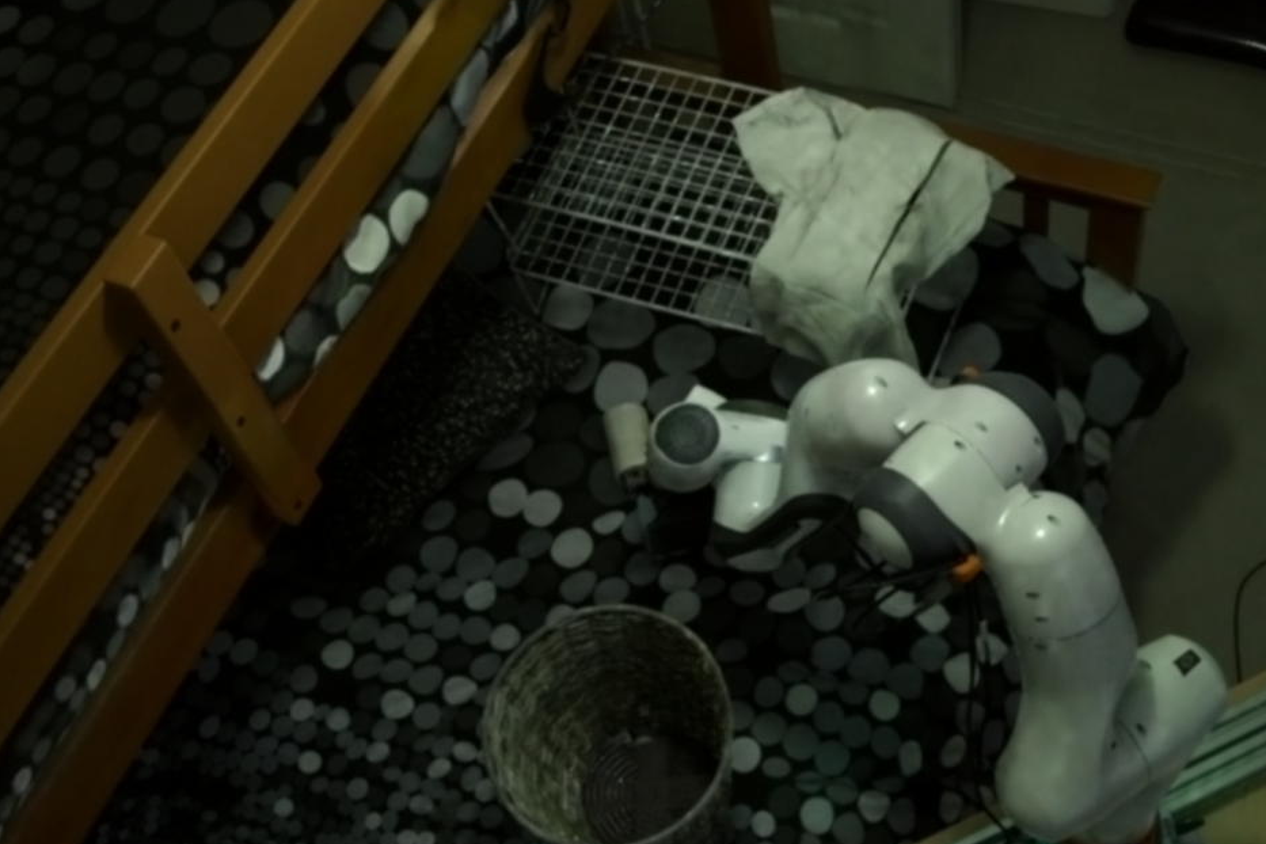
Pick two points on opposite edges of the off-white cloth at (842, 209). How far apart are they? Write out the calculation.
True size ≈ 34.5 cm
Edges: (777, 346), (892, 108)
Apparent size = √((892 − 777)² + (346 − 108)²) = 264 px
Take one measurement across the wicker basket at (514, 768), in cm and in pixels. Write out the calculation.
True size ≈ 27.8 cm
Edges: (480, 733), (732, 742)
Apparent size = √((732 − 480)² + (742 − 733)²) = 252 px
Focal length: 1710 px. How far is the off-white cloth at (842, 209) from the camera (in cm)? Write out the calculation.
Distance from the camera = focal length × true size / apparent size = 1710 × 34.5 / 264 = 223.5 cm
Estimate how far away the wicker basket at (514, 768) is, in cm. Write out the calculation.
Distance from the camera = focal length × true size / apparent size = 1710 × 27.8 / 252 = 188.6 cm
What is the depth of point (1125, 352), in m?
2.548
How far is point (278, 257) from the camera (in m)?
1.509
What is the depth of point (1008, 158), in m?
2.408
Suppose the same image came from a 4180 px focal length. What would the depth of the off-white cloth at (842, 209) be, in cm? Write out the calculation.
Distance from the camera = focal length × true size / apparent size = 4180 × 34.5 / 264 = 546.2 cm
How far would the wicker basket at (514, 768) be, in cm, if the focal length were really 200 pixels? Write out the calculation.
Distance from the camera = focal length × true size / apparent size = 200 × 27.8 / 252 = 22.1 cm
